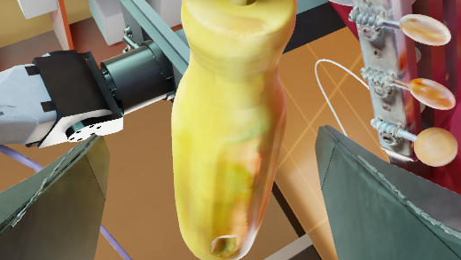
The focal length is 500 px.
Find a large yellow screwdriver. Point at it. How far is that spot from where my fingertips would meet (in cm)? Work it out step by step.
Where the fingertips would meet: pixel (210, 125), depth ≈ 14.2 cm
Large yellow screwdriver: pixel (225, 35), depth ≈ 10.0 cm
Ahead = object depth - fingertip depth = 10.0 - 14.2 = -4.2 cm
Right of the fingertips ≈ 0.5 cm
Down from the fingertips ≈ -2.2 cm
Total distance = sqrt(ahead^2 + right^2 + down^2) = sqrt((-4.2)^2 + 0.5^2 + (-2.2)^2) = 4.8 cm
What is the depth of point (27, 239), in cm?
9.1
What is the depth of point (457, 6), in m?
0.257
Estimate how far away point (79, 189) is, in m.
0.120
